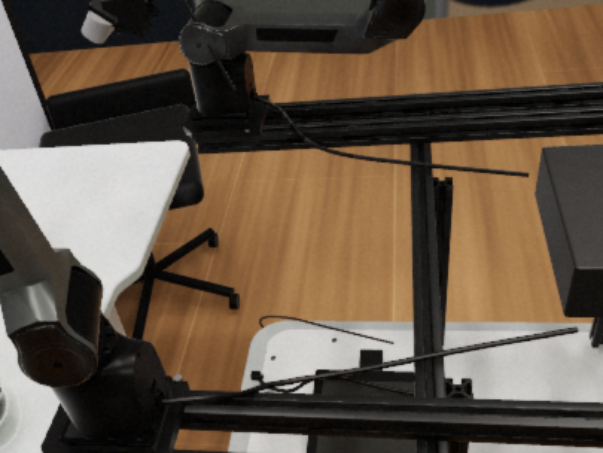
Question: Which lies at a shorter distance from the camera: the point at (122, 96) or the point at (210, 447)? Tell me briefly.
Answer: The point at (210, 447) is nearer the lens.

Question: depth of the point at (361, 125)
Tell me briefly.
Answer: About 1081 millimeters from the camera.

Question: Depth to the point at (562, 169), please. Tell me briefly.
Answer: 844 millimeters, roughly.

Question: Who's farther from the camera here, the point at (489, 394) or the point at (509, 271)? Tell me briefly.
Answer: Probably the point at (509, 271).

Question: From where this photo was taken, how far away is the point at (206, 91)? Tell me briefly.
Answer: Close to 1064 millimeters.

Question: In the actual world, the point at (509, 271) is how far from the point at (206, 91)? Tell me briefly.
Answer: About 1336 millimeters, straight-line.

